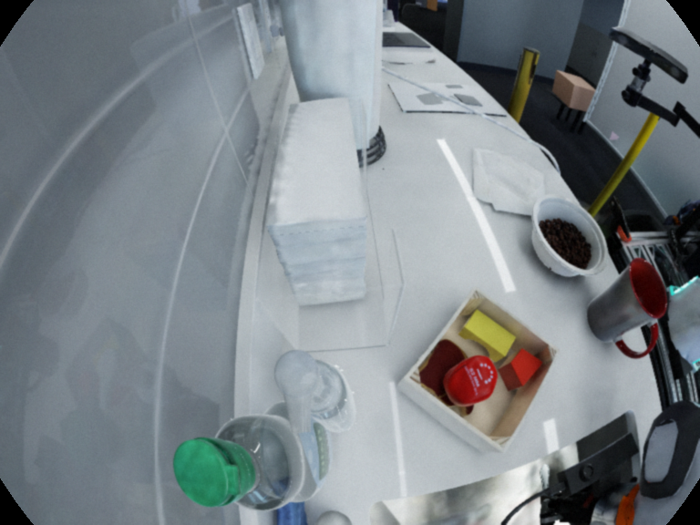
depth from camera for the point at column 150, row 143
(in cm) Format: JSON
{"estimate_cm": 12.6}

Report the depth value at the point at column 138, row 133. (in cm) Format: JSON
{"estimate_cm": 11.3}

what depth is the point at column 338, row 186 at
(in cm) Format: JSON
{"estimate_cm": 24.5}

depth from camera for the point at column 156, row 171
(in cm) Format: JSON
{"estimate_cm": 13.4}

